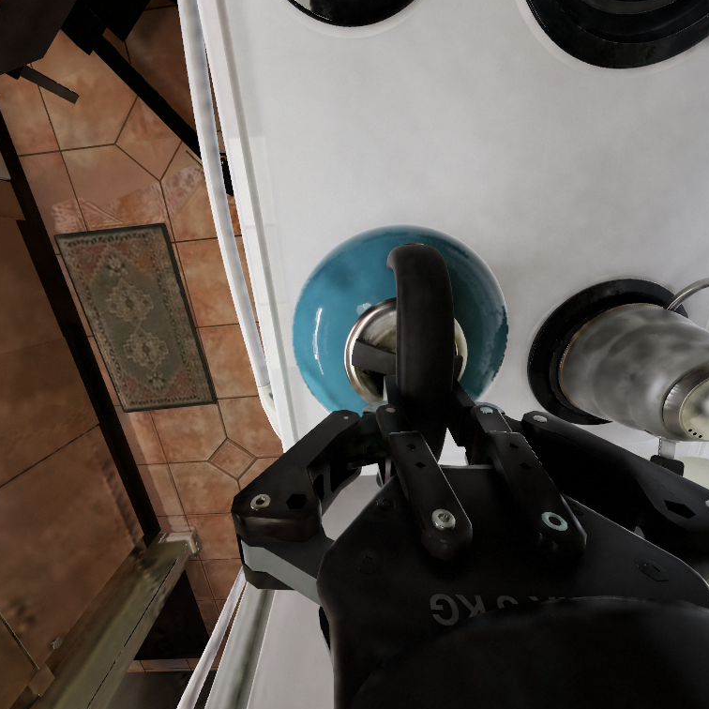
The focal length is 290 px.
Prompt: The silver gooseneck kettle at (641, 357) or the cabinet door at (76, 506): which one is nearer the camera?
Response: the silver gooseneck kettle

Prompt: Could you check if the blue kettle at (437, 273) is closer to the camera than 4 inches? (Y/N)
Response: N

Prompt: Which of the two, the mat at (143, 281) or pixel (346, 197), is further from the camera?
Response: the mat at (143, 281)

